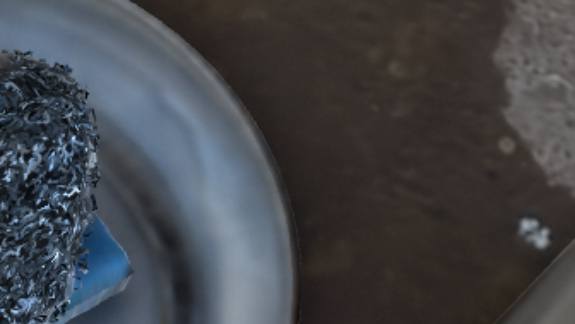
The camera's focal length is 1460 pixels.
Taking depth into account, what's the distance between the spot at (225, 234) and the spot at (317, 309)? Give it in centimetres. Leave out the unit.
3.1

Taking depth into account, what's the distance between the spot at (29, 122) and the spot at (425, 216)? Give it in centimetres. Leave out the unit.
11.7

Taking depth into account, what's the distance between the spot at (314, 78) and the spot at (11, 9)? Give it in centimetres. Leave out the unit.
8.3

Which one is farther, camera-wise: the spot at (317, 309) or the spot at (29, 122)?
spot at (317, 309)

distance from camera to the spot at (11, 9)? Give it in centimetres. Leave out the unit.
38.9

